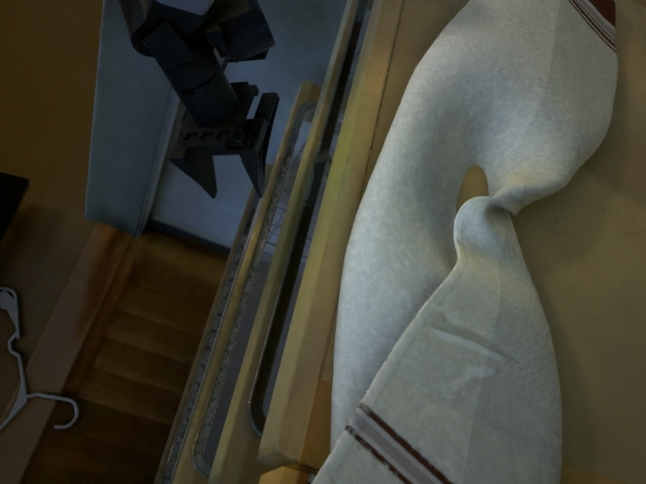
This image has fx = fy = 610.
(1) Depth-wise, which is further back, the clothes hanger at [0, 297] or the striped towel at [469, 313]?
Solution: clothes hanger
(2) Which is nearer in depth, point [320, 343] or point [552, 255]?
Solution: point [320, 343]
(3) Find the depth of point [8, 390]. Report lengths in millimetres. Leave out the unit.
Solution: 1201
